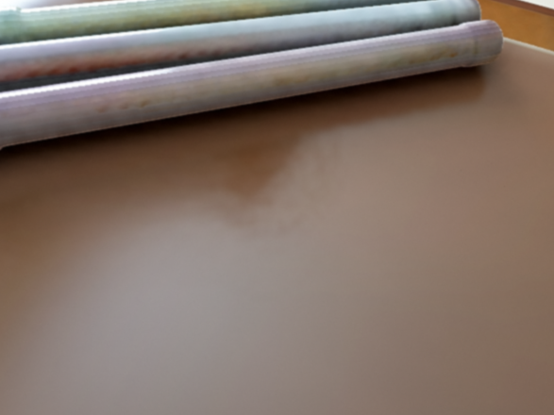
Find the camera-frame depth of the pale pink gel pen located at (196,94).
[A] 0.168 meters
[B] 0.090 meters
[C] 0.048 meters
[B] 0.090 meters
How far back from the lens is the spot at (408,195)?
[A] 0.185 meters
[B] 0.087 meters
[B] 0.087 meters
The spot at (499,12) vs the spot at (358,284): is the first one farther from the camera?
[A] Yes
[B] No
[A] Yes
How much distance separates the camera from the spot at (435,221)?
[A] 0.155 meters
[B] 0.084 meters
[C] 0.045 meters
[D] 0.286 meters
[B] 0.084 meters
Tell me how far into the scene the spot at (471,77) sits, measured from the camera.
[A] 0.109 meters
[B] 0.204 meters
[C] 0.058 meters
[A] 0.109 meters
